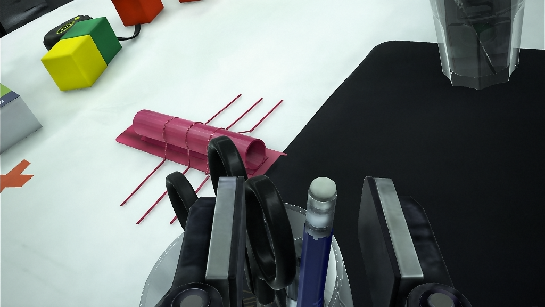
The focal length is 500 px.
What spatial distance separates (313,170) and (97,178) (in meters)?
0.22

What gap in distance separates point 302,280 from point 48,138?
50.2 cm

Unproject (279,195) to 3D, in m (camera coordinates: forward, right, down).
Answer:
(0.159, 0.002, 0.013)

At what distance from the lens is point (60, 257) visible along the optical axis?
411 millimetres

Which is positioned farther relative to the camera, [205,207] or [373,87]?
[373,87]

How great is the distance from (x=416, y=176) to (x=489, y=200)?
52 mm

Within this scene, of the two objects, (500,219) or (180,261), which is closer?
(180,261)

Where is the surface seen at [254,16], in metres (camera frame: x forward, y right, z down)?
(0.667, -0.024, -0.181)

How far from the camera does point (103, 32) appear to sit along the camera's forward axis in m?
0.68

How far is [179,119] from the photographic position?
18.30 inches

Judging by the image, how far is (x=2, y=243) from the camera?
448 millimetres

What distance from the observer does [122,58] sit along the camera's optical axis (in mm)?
686

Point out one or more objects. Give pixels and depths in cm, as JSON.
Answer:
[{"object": "yellow cube", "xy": [67, 54], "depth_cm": 61.5}, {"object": "dark blue pencil", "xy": [327, 200], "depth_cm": 12.4}, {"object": "green cube", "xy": [109, 41], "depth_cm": 68.7}]

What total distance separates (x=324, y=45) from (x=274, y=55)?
2.26 inches

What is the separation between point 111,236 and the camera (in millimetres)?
413

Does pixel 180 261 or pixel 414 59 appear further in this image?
pixel 414 59

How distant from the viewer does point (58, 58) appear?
0.62m

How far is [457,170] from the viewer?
351mm
